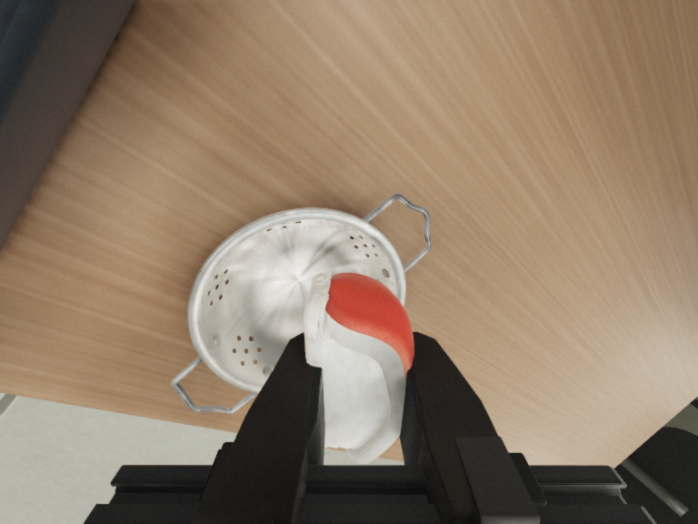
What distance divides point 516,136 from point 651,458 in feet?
4.992

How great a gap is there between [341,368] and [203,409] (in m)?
0.100

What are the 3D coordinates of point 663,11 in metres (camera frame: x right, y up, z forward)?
(0.181, 0.144, 0.166)

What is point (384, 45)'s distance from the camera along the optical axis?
130mm

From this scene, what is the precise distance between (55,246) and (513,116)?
0.237m

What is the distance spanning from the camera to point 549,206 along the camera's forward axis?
204mm

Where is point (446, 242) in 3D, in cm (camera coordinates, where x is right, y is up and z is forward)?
(6.4, 1.3, 18.9)

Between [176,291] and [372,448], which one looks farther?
[176,291]

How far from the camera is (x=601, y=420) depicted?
41.7 centimetres

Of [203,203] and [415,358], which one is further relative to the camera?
[203,203]

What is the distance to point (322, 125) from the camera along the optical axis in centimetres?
13.6

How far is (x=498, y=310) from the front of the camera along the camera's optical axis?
0.236m

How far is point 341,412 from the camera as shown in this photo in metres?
0.082

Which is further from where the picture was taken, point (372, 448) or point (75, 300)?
point (75, 300)

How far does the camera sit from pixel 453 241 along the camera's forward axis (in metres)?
0.190

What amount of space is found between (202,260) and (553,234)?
0.240m

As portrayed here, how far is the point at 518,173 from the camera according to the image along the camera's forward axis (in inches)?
7.20
